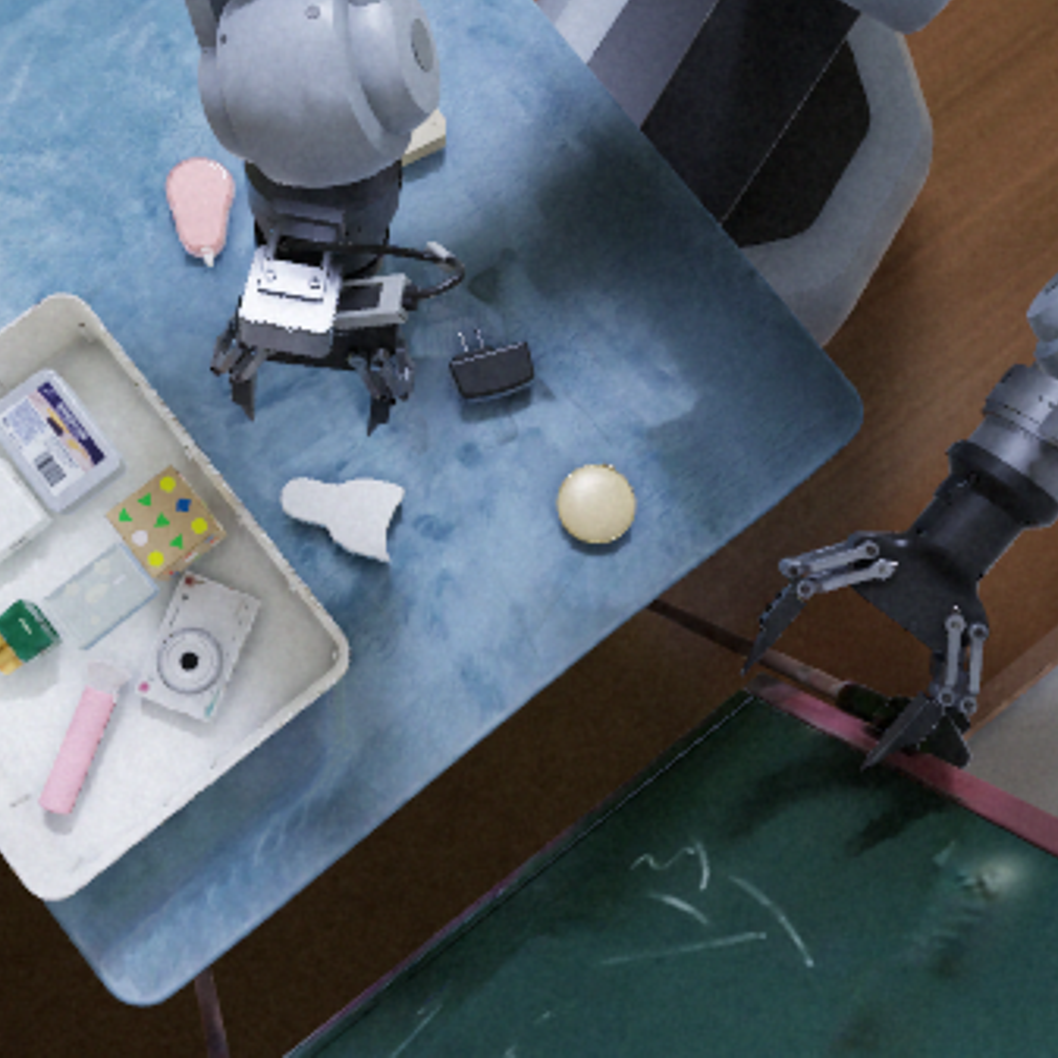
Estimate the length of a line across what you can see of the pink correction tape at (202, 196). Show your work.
Real size ≈ 7.6 cm
Opposite edges: (200, 157), (200, 257)
Size in the image = 257 - 157 = 100 px
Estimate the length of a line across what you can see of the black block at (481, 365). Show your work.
Real size ≈ 6.3 cm
Opposite edges: (445, 372), (529, 356)
Size in the image = √((529 - 445)² + (372 - 356)²) = 86 px
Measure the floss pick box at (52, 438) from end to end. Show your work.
Real size ≈ 9.4 cm
Opposite edges: (15, 388), (95, 495)
Size in the image = √((95 - 15)² + (495 - 388)²) = 134 px
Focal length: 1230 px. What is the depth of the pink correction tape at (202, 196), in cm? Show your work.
Distance from the camera = focal length × real size / size in the image = 1230 × 7.6 / 100 = 93.5 cm
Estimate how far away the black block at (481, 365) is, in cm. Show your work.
Distance from the camera = focal length × real size / size in the image = 1230 × 6.3 / 86 = 90.1 cm
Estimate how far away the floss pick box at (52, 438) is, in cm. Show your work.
Distance from the camera = focal length × real size / size in the image = 1230 × 9.4 / 134 = 86.3 cm
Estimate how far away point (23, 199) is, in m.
0.927
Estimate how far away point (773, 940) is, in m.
0.777
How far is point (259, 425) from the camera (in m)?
0.904
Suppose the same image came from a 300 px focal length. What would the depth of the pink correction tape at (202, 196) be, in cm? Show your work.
Distance from the camera = focal length × real size / size in the image = 300 × 7.6 / 100 = 22.8 cm
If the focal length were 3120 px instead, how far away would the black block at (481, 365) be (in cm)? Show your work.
Distance from the camera = focal length × real size / size in the image = 3120 × 6.3 / 86 = 228.6 cm
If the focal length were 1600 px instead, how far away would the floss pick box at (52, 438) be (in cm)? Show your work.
Distance from the camera = focal length × real size / size in the image = 1600 × 9.4 / 134 = 112.2 cm
